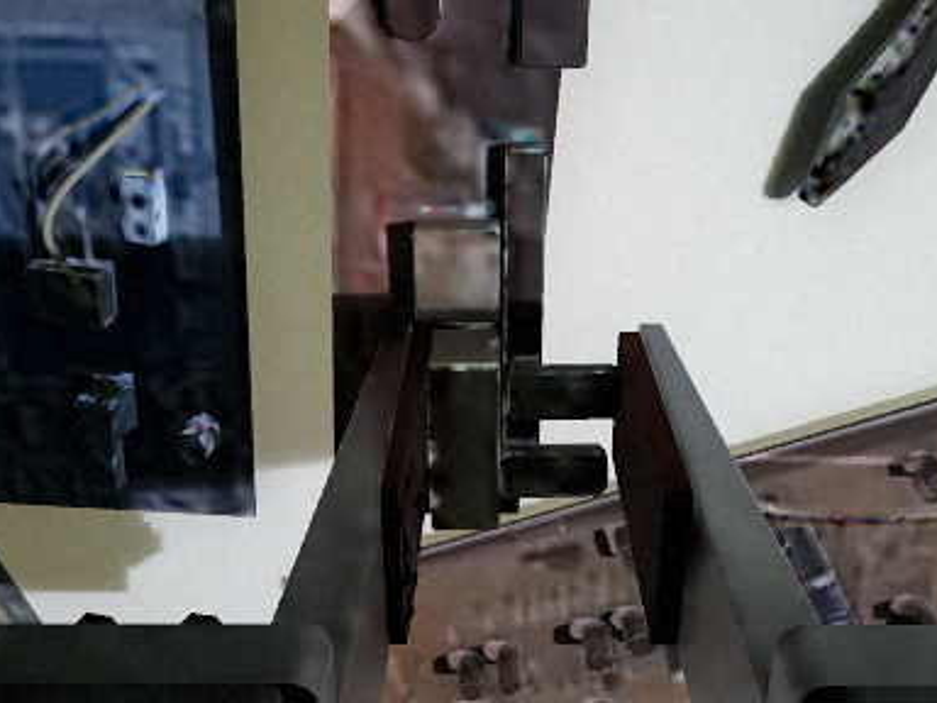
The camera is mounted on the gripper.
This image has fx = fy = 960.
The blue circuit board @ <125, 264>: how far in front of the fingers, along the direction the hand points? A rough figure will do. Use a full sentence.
Ignoring sideways offset, the blue circuit board @ <125, 264> is ahead of the fingertips along the gripper's pointing direction by 3 cm.
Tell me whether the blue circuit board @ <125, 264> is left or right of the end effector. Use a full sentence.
The side of the gripper that the blue circuit board @ <125, 264> is on is the left.
